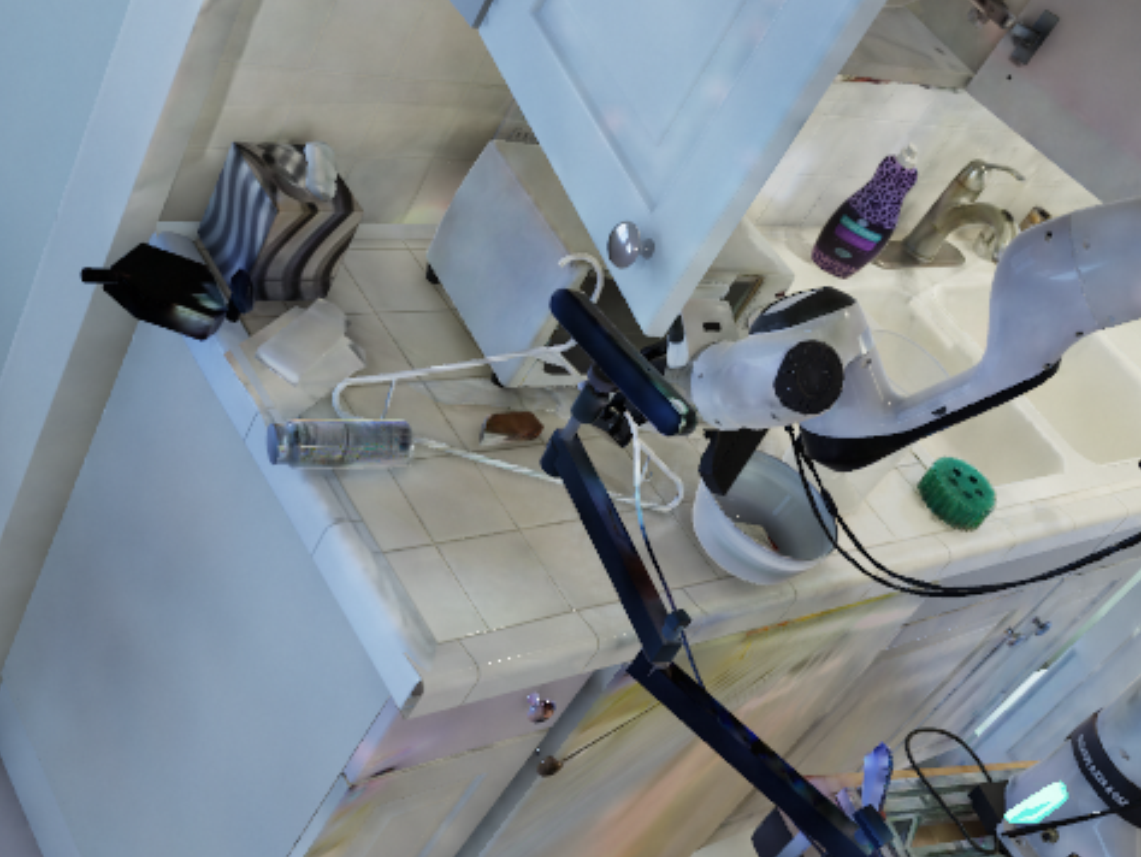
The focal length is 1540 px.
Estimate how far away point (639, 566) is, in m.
1.334
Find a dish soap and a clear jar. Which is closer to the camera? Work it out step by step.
Dish soap: at (865, 227), depth ≈ 233.7 cm
Clear jar: at (367, 448), depth ≈ 154.9 cm
Compare the depths: 154.9 < 233.7
Closer to the camera: clear jar
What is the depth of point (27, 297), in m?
1.904
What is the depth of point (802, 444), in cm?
157.2
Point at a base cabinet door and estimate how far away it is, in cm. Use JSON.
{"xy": [393, 843], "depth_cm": 172.7}
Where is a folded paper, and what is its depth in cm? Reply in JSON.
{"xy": [323, 359], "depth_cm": 166.6}
